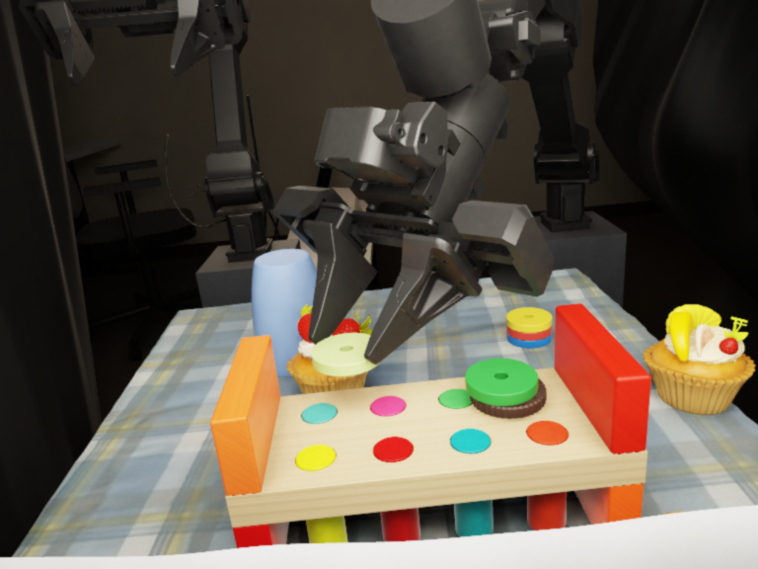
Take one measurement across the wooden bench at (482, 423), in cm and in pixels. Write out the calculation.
Real span ≈ 21.6 cm
Endpoints: (216, 451), (649, 407)
Span in the image = √((649 - 216)² + (451 - 407)²) = 435 px
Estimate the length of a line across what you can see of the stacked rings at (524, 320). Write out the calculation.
Real span ≈ 4.1 cm
Endpoints: (506, 320), (551, 320)
Span in the image = 551 - 506 = 45 px
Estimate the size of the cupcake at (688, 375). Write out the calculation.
Real span ≈ 7.0 cm
Endpoints: (669, 405), (722, 327)
Span in the image = √((722 - 669)² + (405 - 327)²) = 94 px
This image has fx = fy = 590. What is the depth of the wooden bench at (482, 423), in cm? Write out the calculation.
Depth = focal length · real span / span in the image = 590 · 21.6 / 435 = 29.3 cm
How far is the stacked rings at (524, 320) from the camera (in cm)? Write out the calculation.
Depth = focal length · real span / span in the image = 590 · 4.1 / 45 = 53.8 cm
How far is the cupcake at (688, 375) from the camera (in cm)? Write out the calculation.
Depth = focal length · real span / span in the image = 590 · 7.0 / 94 = 43.9 cm
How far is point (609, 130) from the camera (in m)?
1.491
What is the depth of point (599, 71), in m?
1.480
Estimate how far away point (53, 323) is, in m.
1.246
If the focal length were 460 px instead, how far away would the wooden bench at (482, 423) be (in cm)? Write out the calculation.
Depth = focal length · real span / span in the image = 460 · 21.6 / 435 = 22.8 cm
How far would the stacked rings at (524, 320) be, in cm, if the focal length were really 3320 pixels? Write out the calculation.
Depth = focal length · real span / span in the image = 3320 · 4.1 / 45 = 302.5 cm
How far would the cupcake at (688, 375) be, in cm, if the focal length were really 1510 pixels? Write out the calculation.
Depth = focal length · real span / span in the image = 1510 · 7.0 / 94 = 112.4 cm
